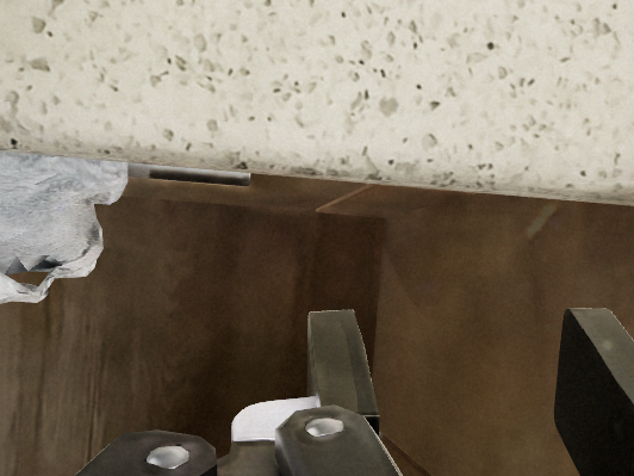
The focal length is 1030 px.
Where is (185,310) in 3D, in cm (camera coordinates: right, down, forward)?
(-14.8, 8.2, 115.7)

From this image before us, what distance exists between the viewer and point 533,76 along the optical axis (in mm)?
321

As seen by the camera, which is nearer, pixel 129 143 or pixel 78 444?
pixel 129 143

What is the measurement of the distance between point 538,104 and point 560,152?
0.64 inches

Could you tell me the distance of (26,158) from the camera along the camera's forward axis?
1.172 feet

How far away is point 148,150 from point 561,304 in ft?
1.048

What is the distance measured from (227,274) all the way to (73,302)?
0.567 ft

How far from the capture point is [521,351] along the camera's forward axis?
2.038ft

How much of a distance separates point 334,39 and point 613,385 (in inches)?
7.56

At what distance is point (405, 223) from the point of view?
3.204 feet

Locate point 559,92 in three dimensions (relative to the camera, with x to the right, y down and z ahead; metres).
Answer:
(0.075, -0.045, 0.322)

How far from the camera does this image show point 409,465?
87.7 centimetres

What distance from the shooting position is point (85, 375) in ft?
3.740

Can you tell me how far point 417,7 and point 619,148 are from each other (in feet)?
0.251

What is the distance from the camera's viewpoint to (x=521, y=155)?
321 mm

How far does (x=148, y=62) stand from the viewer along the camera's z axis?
30.5cm

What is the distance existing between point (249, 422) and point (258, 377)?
1044 mm

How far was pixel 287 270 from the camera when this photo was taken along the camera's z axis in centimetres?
117.4

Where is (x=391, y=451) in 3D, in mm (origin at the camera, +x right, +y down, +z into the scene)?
(70, 200, 952)
